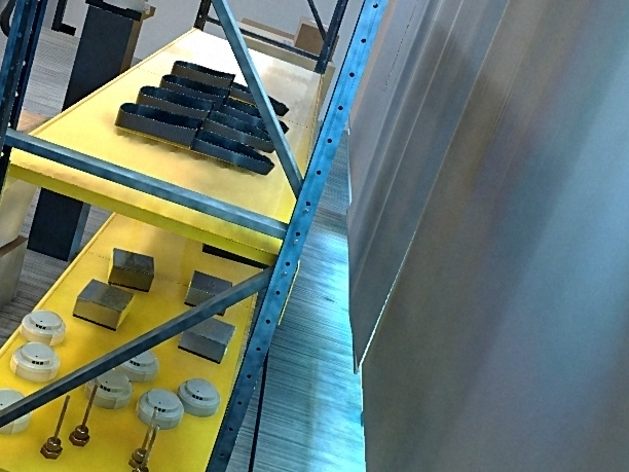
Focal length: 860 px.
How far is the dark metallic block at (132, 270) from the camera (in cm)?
227.4
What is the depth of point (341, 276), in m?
3.464
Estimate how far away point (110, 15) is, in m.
2.546
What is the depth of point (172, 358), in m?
2.002
